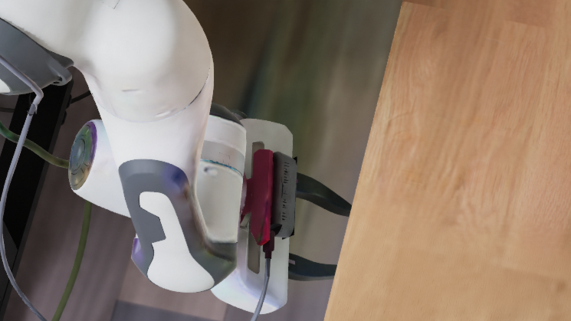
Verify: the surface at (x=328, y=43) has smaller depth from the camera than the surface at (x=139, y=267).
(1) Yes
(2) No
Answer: (2) No
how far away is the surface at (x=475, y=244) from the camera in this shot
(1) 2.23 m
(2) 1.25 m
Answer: (1) 2.23 m
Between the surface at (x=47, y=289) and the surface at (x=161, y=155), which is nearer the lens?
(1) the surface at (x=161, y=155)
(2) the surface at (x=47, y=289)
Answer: (1) the surface at (x=161, y=155)
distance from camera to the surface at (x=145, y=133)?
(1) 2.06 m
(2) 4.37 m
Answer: (1) 2.06 m
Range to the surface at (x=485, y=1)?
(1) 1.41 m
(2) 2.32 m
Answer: (2) 2.32 m
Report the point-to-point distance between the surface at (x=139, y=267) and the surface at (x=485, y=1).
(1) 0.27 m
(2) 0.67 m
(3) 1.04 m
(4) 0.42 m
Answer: (4) 0.42 m
